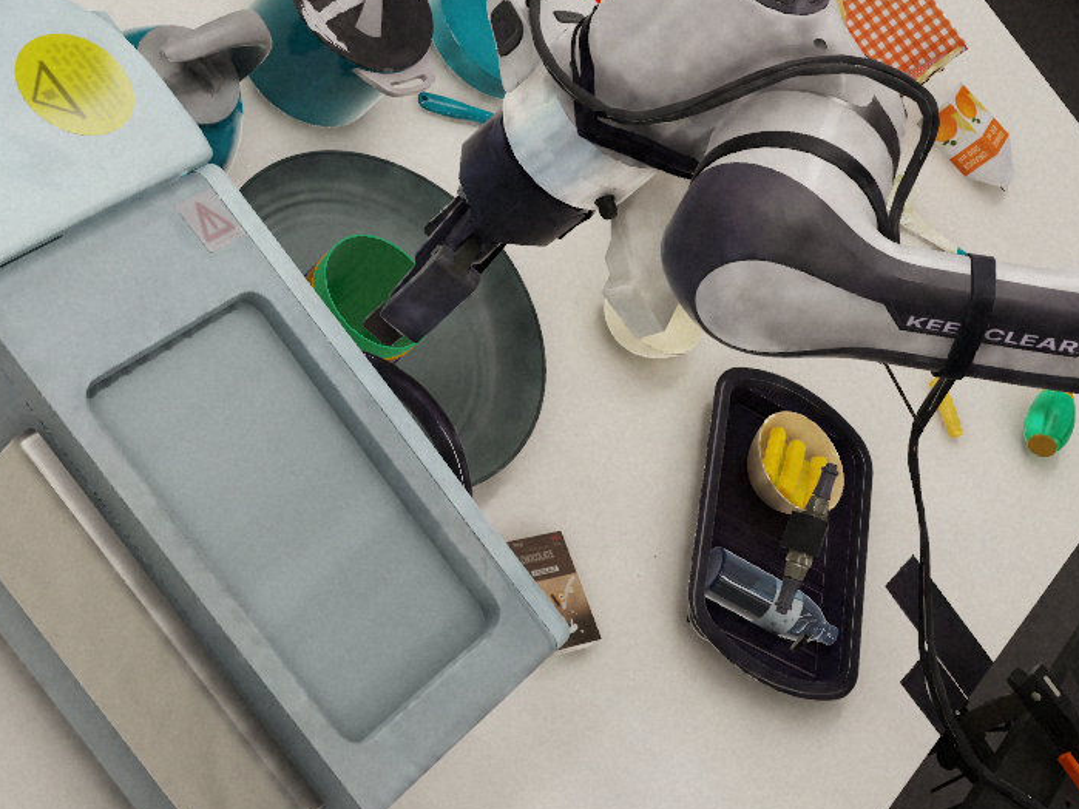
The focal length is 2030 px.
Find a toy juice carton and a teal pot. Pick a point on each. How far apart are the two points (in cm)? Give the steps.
Toy juice carton: at (991, 156), depth: about 183.6 cm
Teal pot: at (301, 79), depth: about 136.4 cm
Offset across the image: about 55.0 cm
Depth offset = 183.6 - 136.4 = 47.2 cm
Distance = sqrt(offset across the image^2 + depth offset^2) = sqrt(55.0^2 + 47.2^2) = 72.5 cm
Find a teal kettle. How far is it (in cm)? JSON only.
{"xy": [236, 27], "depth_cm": 123.6}
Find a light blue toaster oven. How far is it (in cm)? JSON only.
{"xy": [249, 544], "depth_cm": 100.7}
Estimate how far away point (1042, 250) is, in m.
1.887
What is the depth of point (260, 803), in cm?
98.4
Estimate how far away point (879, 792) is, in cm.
146.2
